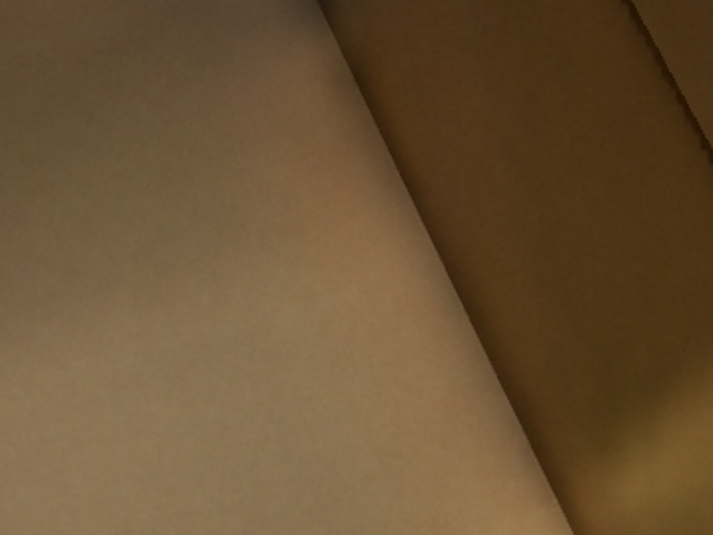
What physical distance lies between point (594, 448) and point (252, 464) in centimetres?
5.6

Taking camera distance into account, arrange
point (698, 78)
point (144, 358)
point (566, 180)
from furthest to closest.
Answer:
point (144, 358) → point (566, 180) → point (698, 78)

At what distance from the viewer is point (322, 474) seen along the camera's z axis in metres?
0.256

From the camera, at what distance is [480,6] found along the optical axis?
0.245 meters

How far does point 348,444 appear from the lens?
0.260 meters

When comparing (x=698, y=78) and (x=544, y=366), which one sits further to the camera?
(x=544, y=366)

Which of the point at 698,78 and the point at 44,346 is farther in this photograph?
the point at 44,346

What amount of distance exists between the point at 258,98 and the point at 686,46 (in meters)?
0.104

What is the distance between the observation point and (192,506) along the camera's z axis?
24.8 centimetres

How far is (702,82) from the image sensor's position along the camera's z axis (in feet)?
0.647

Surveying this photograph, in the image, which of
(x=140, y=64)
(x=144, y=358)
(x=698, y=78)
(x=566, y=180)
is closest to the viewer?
(x=698, y=78)

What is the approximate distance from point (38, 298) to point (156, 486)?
0.122ft

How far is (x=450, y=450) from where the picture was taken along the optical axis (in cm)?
26.4

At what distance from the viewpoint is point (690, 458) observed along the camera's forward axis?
8.92 inches

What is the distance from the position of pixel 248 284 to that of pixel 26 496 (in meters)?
0.053

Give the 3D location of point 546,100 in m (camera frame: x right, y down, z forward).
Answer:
(0.029, -0.025, 0.235)

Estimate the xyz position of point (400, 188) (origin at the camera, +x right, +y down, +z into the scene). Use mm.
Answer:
(8, -14, 284)

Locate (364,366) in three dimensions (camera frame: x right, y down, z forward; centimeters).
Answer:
(0.1, 1.7, 26.7)

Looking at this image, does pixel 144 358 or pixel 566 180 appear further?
pixel 144 358

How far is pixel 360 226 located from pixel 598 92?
0.222 feet

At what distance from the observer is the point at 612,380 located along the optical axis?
24.0 centimetres

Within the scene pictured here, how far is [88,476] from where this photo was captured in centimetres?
24.5

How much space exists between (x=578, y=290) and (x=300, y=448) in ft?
0.176
